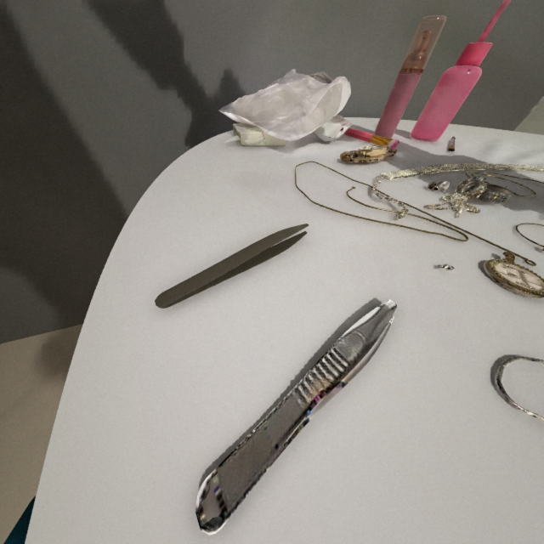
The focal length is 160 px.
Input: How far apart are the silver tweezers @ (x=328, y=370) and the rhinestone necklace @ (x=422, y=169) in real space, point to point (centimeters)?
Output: Approx. 26.9 cm.
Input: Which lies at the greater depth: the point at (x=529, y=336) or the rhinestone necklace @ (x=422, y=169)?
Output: The rhinestone necklace @ (x=422, y=169).
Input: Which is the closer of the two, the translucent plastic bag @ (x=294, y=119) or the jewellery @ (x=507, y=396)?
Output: The jewellery.
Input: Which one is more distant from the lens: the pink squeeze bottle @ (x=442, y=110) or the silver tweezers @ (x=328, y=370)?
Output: The pink squeeze bottle.
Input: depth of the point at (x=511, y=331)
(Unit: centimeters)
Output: Approx. 6.9 cm.
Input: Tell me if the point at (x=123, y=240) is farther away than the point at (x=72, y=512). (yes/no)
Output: Yes.
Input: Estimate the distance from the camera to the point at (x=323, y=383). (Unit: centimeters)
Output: Approx. 5.2 cm.
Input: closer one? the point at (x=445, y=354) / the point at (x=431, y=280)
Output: The point at (x=445, y=354).
